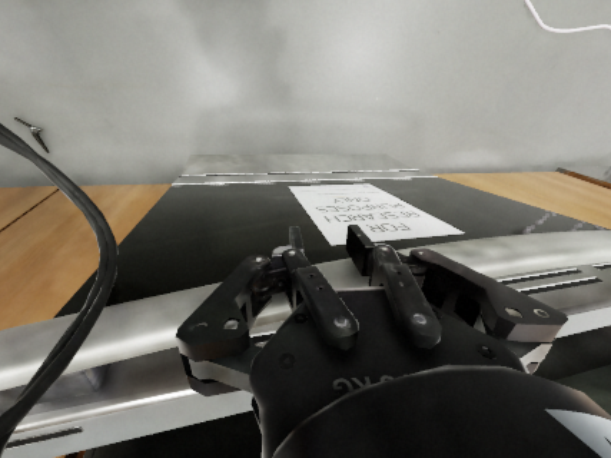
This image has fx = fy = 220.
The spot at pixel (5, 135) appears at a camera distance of 3.3 inches.
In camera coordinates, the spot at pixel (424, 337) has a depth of 2.8 inches.
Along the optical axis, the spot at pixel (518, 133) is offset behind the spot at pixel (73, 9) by 24.6 inches.
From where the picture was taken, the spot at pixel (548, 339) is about 3.3 inches away.
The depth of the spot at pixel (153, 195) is 24.6 inches.
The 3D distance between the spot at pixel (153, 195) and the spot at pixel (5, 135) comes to 25.1 inches.
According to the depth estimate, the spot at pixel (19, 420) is 2.2 inches from the camera.
